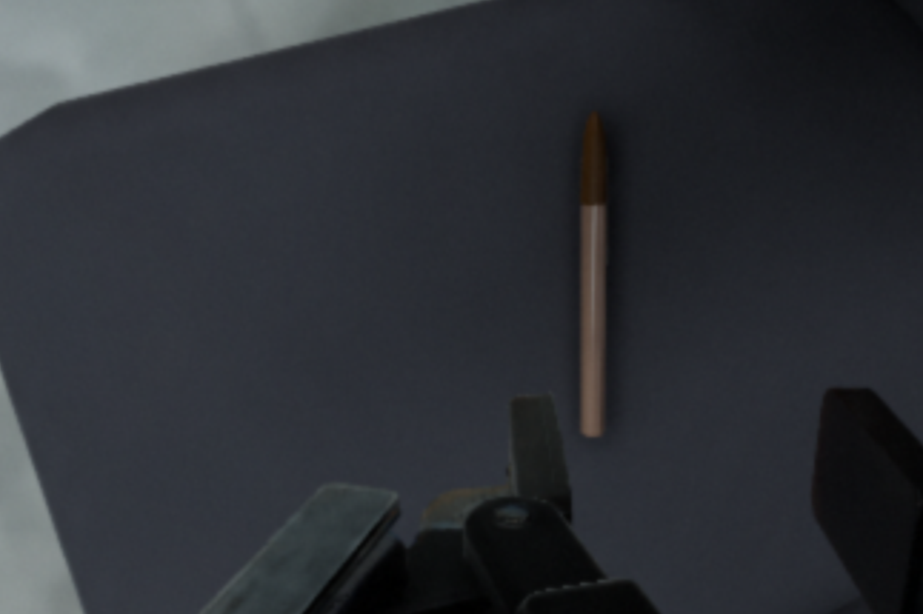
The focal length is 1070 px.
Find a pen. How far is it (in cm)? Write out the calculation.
Position in the image: (595, 355)
Edge pixels: (594, 111), (594, 436)
Apparent size = 436 − 111 = 325 px
Real size ≈ 12.7 cm
Depth = focal length × real size ÷ apparent size = 1070 × 12.7 ÷ 325 = 41.8 cm
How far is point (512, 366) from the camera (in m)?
0.439
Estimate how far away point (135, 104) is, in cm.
42.7
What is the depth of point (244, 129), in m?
0.419
